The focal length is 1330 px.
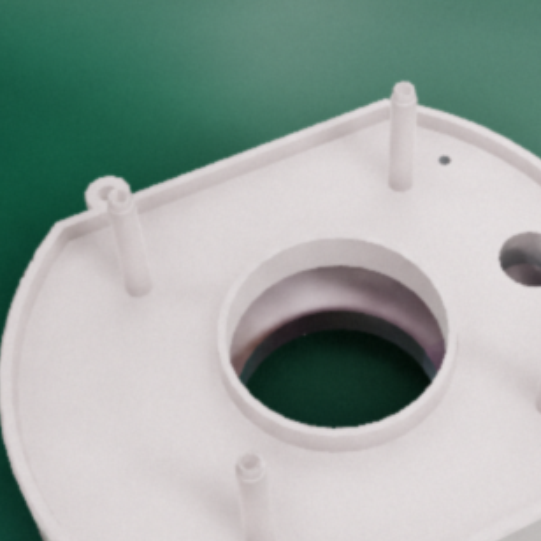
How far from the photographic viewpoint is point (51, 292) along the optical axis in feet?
0.511

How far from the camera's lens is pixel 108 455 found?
0.143m

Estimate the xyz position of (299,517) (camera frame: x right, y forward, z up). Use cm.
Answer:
(0.3, 13.8, -2.5)

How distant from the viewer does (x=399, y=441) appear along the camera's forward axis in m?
0.142

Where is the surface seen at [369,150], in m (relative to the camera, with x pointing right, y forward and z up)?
(0.012, 0.165, 0.015)

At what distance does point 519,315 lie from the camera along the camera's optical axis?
0.150 metres

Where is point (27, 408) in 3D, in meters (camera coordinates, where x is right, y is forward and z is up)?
(-0.026, 0.147, -0.015)

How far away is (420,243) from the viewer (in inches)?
6.18

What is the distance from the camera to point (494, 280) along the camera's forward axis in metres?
0.153

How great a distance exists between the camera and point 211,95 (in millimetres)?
207

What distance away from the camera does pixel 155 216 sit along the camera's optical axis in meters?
0.161

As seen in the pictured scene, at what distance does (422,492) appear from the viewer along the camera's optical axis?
139 millimetres
